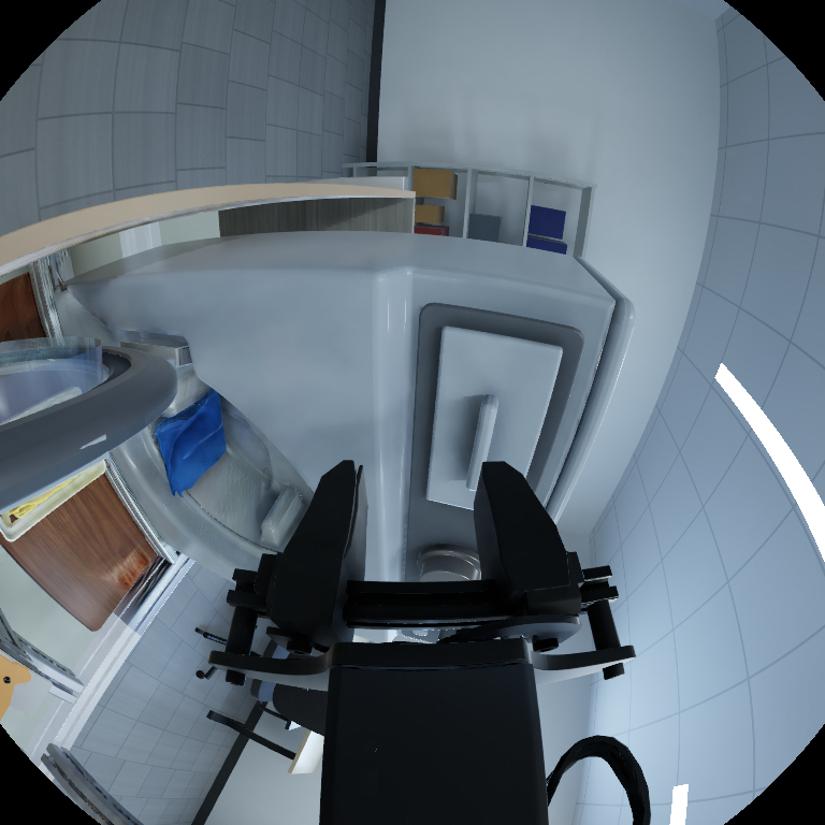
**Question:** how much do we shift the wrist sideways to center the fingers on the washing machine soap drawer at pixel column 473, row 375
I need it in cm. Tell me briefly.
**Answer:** Roughly 2.2 cm right.

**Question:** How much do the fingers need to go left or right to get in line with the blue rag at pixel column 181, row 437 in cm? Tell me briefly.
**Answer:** Should be 26.1 cm left.

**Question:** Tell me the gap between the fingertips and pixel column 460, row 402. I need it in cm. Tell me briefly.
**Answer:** approx 5.3 cm

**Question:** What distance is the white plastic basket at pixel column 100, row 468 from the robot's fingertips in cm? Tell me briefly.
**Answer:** approx 37.6 cm

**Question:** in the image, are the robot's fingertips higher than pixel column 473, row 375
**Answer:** No.

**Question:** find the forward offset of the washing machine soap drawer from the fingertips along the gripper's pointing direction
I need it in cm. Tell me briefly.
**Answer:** About 4.9 cm, forward only.

